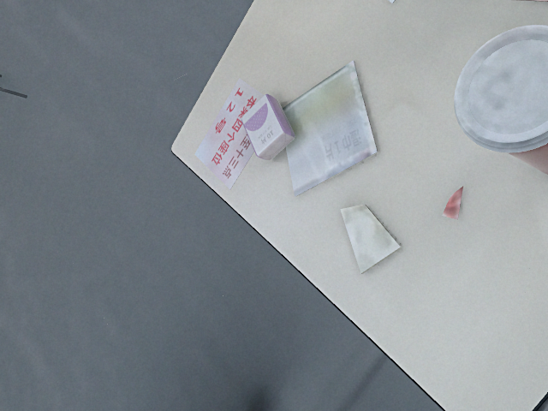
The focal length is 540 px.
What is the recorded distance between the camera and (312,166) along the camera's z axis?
632mm

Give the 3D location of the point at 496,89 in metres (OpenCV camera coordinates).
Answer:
(0.154, -0.081, 0.378)

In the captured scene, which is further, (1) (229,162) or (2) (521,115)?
(1) (229,162)

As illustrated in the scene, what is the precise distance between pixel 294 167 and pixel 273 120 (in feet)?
0.202

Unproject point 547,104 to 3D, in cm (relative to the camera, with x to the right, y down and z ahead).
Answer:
(17.7, -6.6, 35.3)

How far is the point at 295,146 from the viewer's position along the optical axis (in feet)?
2.150

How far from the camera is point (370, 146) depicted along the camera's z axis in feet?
1.905

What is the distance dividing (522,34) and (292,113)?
0.330 metres

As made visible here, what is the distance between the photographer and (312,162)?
0.632 metres

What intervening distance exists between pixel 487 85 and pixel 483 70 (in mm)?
12

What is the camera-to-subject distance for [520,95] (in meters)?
0.366

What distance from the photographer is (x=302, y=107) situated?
655 mm

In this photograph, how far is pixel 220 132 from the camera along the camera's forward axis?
75.7 centimetres

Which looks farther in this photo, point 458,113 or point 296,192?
point 296,192

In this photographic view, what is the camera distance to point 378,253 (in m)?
0.546

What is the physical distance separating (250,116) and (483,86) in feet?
1.134

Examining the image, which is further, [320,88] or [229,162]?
[229,162]
